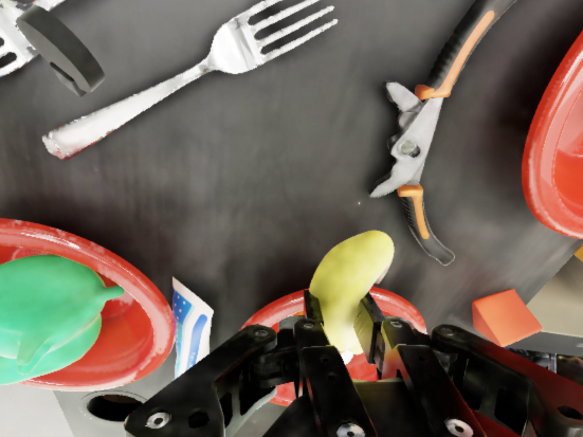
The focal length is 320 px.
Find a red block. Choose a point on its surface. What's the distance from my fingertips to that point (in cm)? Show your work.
Where the fingertips would meet: pixel (334, 308), depth ≈ 17.5 cm
Red block: pixel (502, 309), depth ≈ 32.3 cm
Ahead = object depth - fingertip depth = 32.3 - 17.5 = 14.8 cm
Right of the fingertips ≈ 18.2 cm
Down from the fingertips ≈ 2.1 cm
Straight-line distance = √(ahead² + right² + down²) = √(14.8² + 18.2² + 2.1²) = 23.6 cm
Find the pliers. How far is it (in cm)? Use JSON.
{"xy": [448, 70], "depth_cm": 18.3}
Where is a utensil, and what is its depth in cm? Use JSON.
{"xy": [240, 42], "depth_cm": 17.7}
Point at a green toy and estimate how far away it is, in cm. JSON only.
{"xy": [34, 311], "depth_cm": 18.8}
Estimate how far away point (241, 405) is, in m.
0.116
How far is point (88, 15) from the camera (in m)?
0.166
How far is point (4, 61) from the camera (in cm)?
17.5
